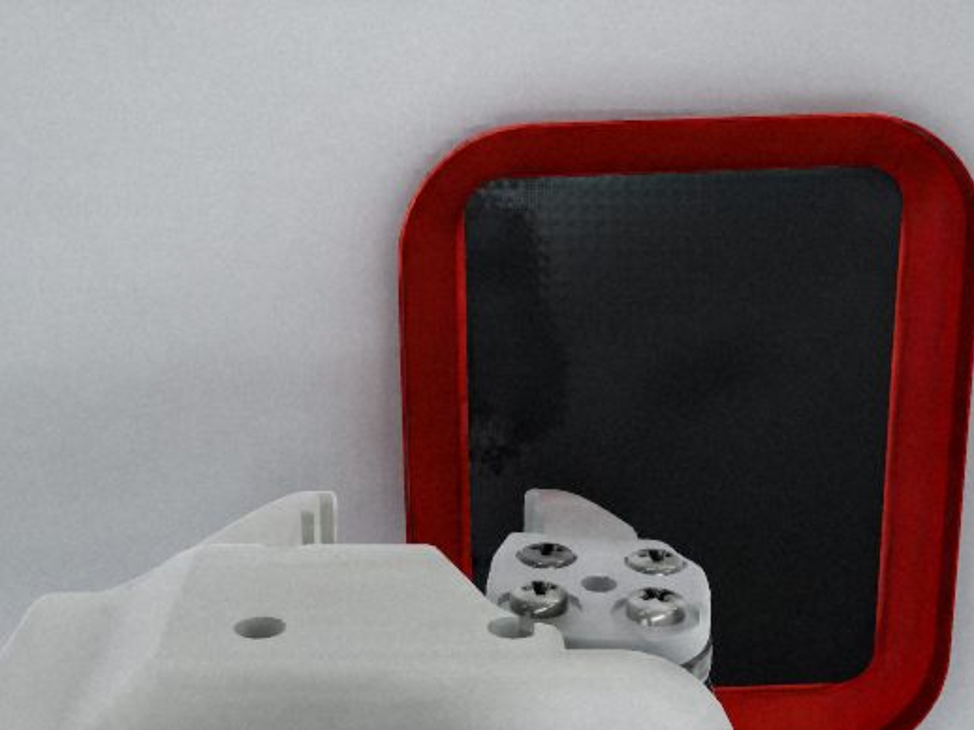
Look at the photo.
<question>In the wrist cam view, is the spot at pixel (15, 268) up or down from where the gripper points, and by how much?</question>
<answer>up: 3.2 centimetres</answer>
<question>If the end effector should aim straight at the spot at pixel (754, 168), what in-plane move is needed?</question>
<answer>right: 5.0 centimetres, up: 4.8 centimetres</answer>
<question>How far away along the pointing direction is the spot at pixel (754, 168) from the gripper fingertips?</question>
<answer>~2.1 centimetres</answer>
<question>Is the spot at pixel (15, 268) left or right of the robot hand?</question>
<answer>left</answer>
<question>Robot, how far forward along the tool axis is the spot at pixel (15, 268) from your fingertips?</question>
<answer>~2.2 centimetres</answer>
